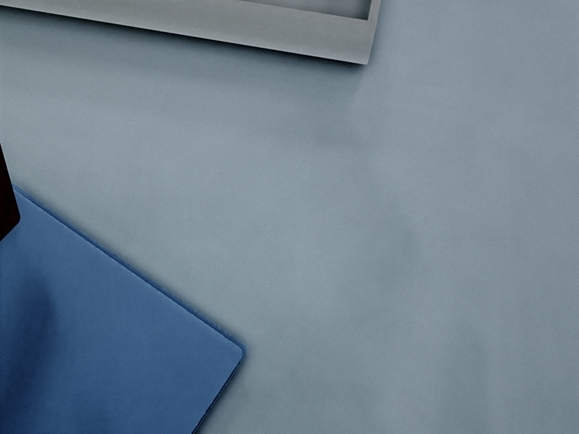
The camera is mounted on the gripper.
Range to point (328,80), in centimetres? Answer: About 14.1 centimetres
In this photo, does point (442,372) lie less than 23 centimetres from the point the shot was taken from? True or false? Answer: True
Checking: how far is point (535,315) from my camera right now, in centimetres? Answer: About 12.8 centimetres
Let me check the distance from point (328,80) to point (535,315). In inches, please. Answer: About 3.1 inches
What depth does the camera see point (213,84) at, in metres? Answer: About 0.142 metres
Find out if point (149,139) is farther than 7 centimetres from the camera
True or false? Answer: True
